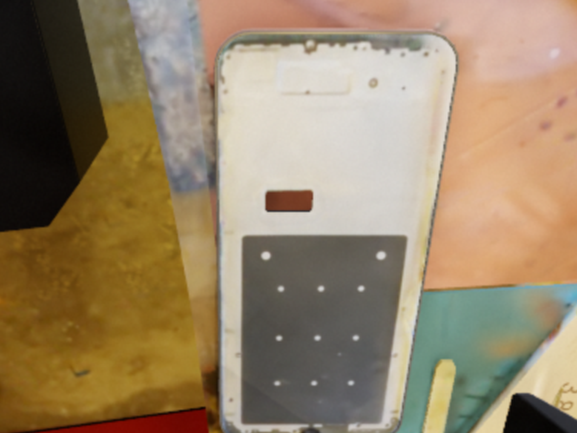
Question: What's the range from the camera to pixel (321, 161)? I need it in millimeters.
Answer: Roughly 178 mm.

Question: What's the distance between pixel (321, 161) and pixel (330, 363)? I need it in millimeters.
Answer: Looks like 77 mm.

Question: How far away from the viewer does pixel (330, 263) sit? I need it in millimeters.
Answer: Around 193 mm.

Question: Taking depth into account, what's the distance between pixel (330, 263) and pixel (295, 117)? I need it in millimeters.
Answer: That's roughly 51 mm.

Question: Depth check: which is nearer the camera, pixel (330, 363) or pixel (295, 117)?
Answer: Pixel (295, 117) is the nearer one.

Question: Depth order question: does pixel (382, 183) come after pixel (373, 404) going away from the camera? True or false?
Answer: false

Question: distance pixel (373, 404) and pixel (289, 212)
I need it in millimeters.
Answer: My estimate is 86 mm.

